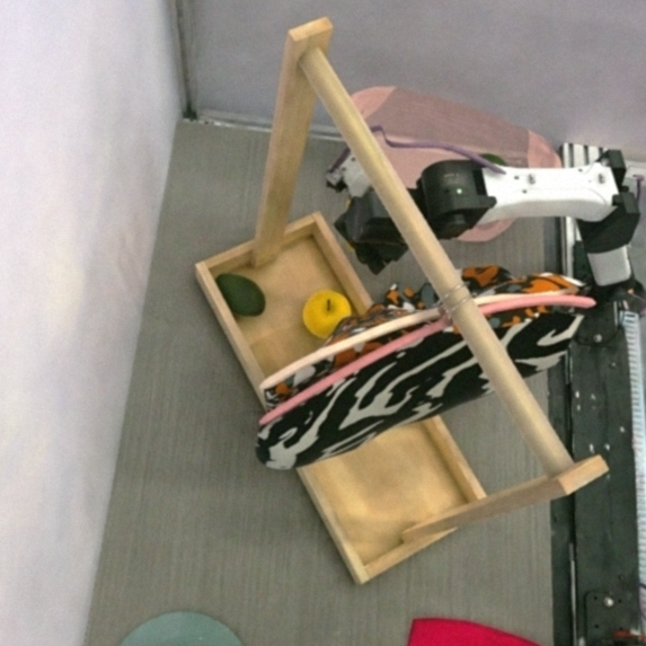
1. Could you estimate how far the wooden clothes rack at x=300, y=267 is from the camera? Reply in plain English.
The wooden clothes rack at x=300, y=267 appears at a camera distance of 52.5 in.
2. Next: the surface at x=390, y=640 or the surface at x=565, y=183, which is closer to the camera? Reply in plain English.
Of the surface at x=390, y=640 and the surface at x=565, y=183, the shallower in depth is the surface at x=565, y=183.
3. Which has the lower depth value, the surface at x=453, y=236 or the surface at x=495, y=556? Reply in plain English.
In the comparison between the surface at x=453, y=236 and the surface at x=495, y=556, the closer to the camera is the surface at x=453, y=236.
